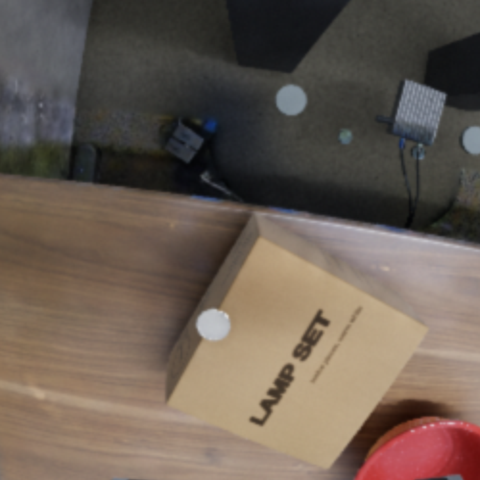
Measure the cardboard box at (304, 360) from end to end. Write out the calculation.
Physical size: about 16.4 cm
Endpoints: (200, 301), (377, 402)
Size in the image = sqrt((377 - 200)^2 + (402 - 301)^2) = 204 px
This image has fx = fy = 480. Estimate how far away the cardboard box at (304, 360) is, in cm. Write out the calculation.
Distance = focal length * physical size / size in the image = 480 * 16.4 / 204 = 38.6 cm
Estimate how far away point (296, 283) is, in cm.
33.1
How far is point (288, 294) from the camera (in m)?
0.334
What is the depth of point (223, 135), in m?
1.208
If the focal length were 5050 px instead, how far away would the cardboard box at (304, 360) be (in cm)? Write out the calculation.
Distance = focal length * physical size / size in the image = 5050 * 16.4 / 204 = 406.0 cm
